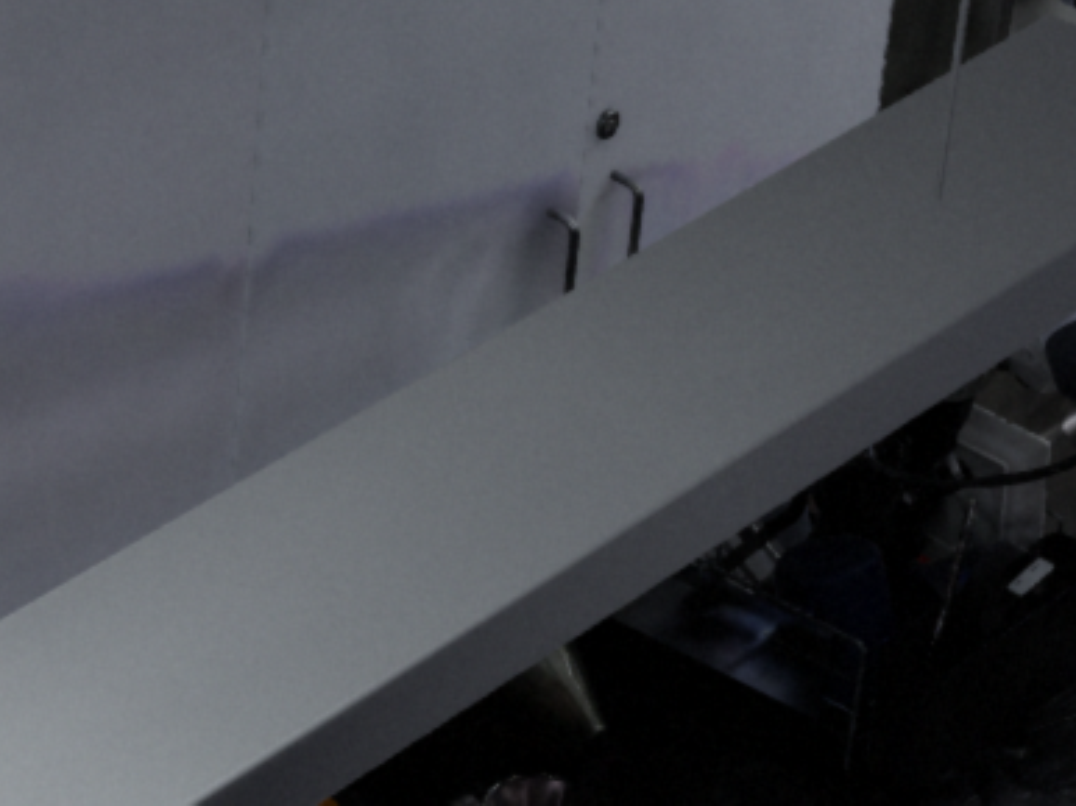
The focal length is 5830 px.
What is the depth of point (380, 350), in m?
4.195
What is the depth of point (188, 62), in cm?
385.9
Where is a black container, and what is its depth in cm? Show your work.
Position in the image: (1004, 587)
Edge pixels: (963, 618), (1026, 552)
Span in the image = sqrt((1026 - 963)**2 + (618 - 552)**2) = 91 px
Real span ~ 7.5 cm
Distance from the camera = focal length * real span / span in the image = 5830 * 7.5 / 91 = 480.5 cm
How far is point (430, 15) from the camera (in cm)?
408.0
